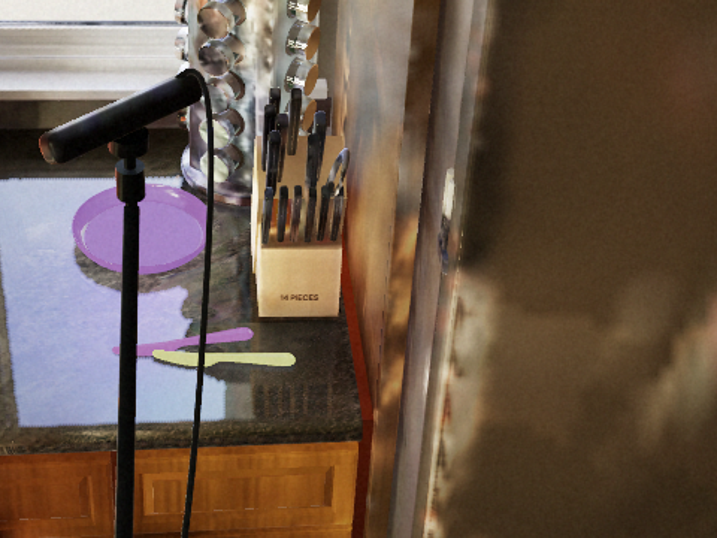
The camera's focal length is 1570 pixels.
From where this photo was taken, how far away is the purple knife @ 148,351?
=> 1.93 metres.
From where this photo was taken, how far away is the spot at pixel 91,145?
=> 1.44 metres.
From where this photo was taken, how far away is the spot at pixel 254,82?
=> 2.07 metres.
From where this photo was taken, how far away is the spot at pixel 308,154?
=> 1.81 metres.
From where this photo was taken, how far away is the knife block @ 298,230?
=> 1.91 metres.
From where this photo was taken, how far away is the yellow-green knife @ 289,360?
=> 1.93 metres.
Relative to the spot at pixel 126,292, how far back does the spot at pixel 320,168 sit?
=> 0.41 metres.
